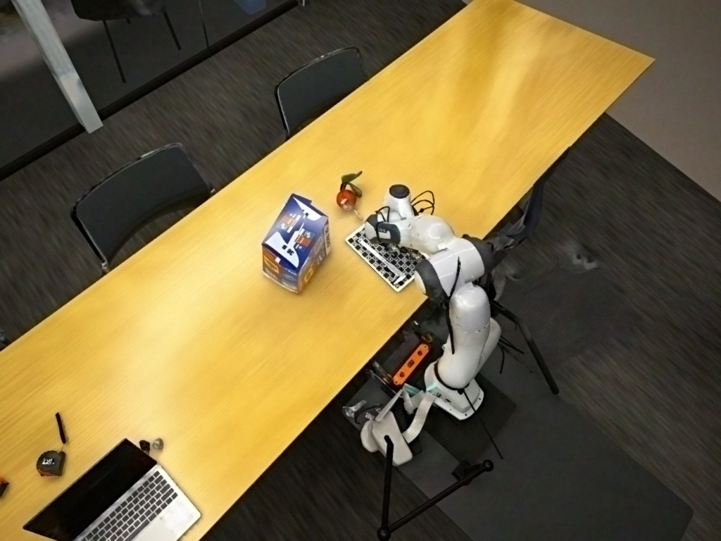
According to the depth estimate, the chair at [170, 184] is 1.98 meters from the camera.
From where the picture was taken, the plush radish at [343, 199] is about 2.02 meters away.
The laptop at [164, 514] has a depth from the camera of 1.52 meters.
